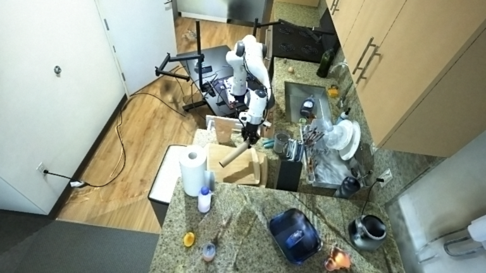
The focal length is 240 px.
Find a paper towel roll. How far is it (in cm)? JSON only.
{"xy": [197, 158], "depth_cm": 112.9}
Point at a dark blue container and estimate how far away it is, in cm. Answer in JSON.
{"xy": [312, 243], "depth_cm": 120.1}
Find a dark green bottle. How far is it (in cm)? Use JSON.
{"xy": [326, 60], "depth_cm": 220.2}
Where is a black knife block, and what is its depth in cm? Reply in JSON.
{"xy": [285, 178], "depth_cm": 141.4}
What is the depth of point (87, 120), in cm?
232.5
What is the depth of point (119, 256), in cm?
194.0
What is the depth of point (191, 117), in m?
2.993
